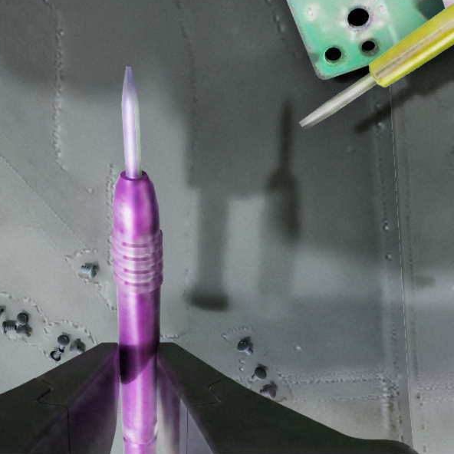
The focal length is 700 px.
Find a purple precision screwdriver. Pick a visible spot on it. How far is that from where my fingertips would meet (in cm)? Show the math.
Where the fingertips would meet: at (143, 356), depth ≈ 16.2 cm
Purple precision screwdriver: at (138, 362), depth ≈ 15.5 cm
Ahead = object depth − fingertip depth = 15.5 − 16.2 = -0.7 cm
Right of the fingertips ≈ -0.1 cm
Down from the fingertips ≈ 0.0 cm
Straight-line distance = √(ahead² + right² + down²) = √((-0.7)² + (-0.1)² + 0.0²) = 0.7 cm
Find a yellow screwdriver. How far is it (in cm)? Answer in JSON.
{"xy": [429, 41], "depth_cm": 13.3}
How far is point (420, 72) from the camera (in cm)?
16.1
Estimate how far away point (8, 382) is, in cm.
26.9
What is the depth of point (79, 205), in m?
0.211
